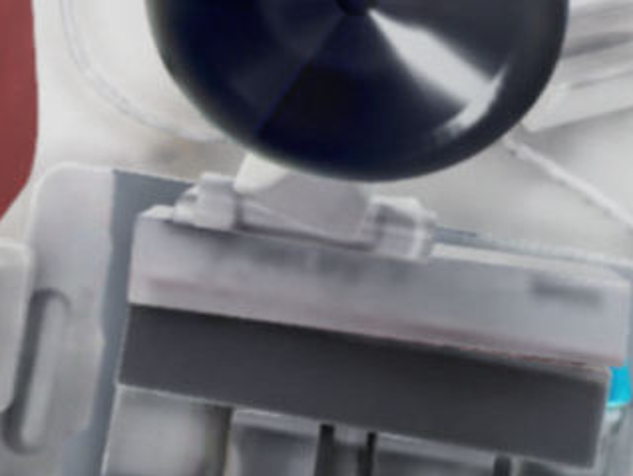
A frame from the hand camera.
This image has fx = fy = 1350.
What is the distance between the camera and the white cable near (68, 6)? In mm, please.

About 297 millimeters.

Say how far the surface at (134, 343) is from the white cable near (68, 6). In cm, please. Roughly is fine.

About 8 centimeters apart.

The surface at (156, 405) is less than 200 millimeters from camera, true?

Nope

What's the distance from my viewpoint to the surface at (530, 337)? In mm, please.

Approximately 267 millimeters.

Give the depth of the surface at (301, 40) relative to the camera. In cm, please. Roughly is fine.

Roughly 19 centimeters.

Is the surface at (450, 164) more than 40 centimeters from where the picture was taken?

Nope

